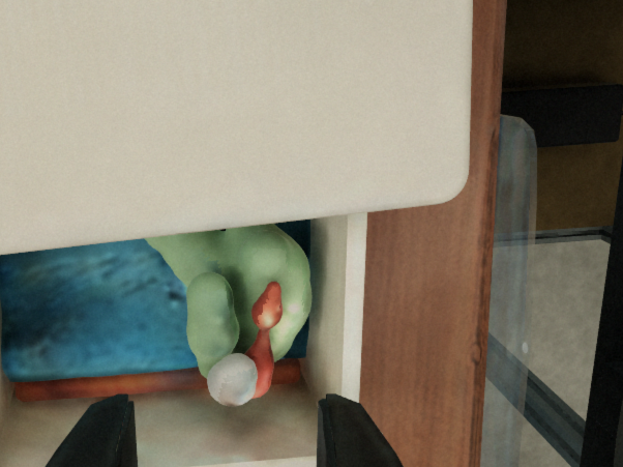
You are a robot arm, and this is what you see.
is point (329, 276) more right than the gripper fingers
Answer: yep
Relative to the gripper, where exactly is the green plush toy: left/right, above/below, ahead/behind?
Answer: left by 0.1 cm, up by 3.3 cm and forward by 3.1 cm
How far forward along the gripper's pointing direction does point (329, 276) sit relative to the gripper's fingertips?
Answer: 3.6 cm
Work out how far left or right point (458, 290) is from the claw.
Answer: right by 9.0 cm
If the hand keeps moving straight where it points, how far until the fingertips are level with point (458, 290)?
Answer: 11.3 cm
